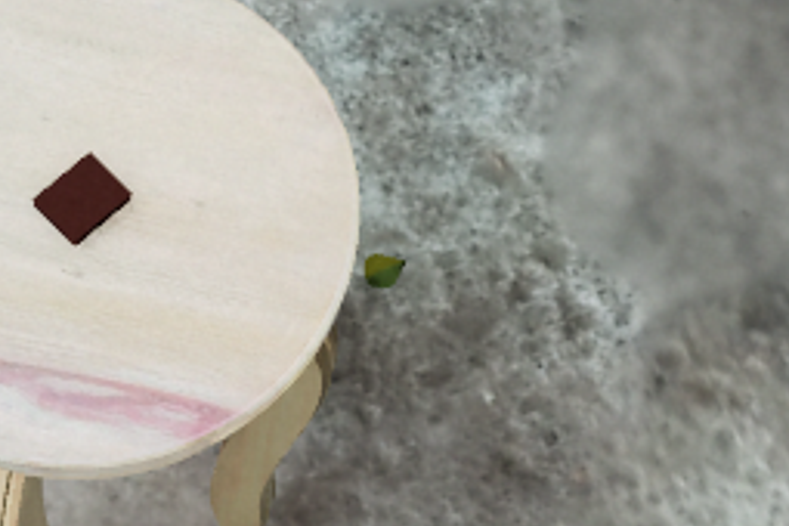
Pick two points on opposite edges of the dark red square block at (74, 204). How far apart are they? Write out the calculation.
Real span ≈ 4.5 cm
Edge pixels: (52, 223), (113, 173)
Span in the image = √((113 − 52)² + (223 − 173)²) = 79 px
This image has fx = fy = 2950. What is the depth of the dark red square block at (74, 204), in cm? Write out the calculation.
Depth = focal length × real span ÷ span in the image = 2950 × 4.5 ÷ 79 = 168.0 cm
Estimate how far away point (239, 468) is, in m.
1.997
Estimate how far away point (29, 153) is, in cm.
170.0
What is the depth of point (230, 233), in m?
1.699
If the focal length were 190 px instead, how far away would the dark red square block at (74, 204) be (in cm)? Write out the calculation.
Depth = focal length × real span ÷ span in the image = 190 × 4.5 ÷ 79 = 10.8 cm
